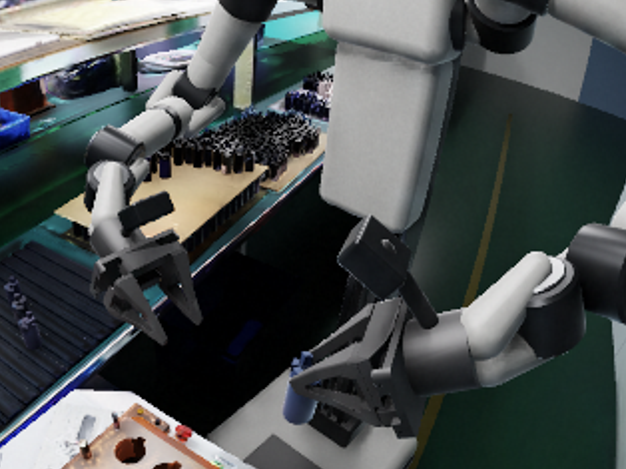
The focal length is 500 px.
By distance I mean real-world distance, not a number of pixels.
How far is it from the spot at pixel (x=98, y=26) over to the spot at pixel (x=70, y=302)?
623 millimetres
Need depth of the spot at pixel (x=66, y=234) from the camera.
983 millimetres
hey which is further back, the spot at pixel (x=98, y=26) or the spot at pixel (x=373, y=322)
the spot at pixel (x=98, y=26)
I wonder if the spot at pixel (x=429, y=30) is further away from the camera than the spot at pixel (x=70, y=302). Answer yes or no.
no
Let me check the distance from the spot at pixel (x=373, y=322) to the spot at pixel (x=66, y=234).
852 millimetres
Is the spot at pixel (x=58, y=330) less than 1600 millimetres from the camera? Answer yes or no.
yes
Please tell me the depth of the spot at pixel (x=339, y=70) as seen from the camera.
729 millimetres
